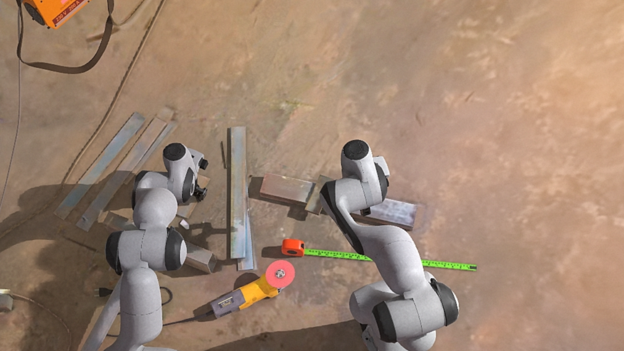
Distance of the rectangular metal bar at column 274, row 184 relative to the flat bar at column 238, row 225? Roughly is fine. roughly 0.2 meters
what is distance between the spot at column 55, row 20 and the orange tape measure at column 296, row 249
Roughly is fine. roughly 1.0 meters
How far apart are the spot at column 225, row 303 and the spot at column 124, row 334 in real space, point to point? Roughly is fine. roughly 0.5 meters
The rectangular metal bar at column 274, row 184 — depth? Roughly is fine. roughly 3.3 meters
Which is at less depth: the spot at column 124, row 334 or the flat bar at column 238, row 225? the spot at column 124, row 334
how far away is the orange tape measure at column 296, row 249 from the camera in this shot
Roughly is fine. roughly 3.1 meters
In this picture, how far from the camera is the spot at column 355, row 255? Roughly is fine. roughly 3.2 meters
Give me the direct distance from the spot at column 355, row 255 to the spot at column 365, row 290. Roughly is fine. roughly 0.5 meters
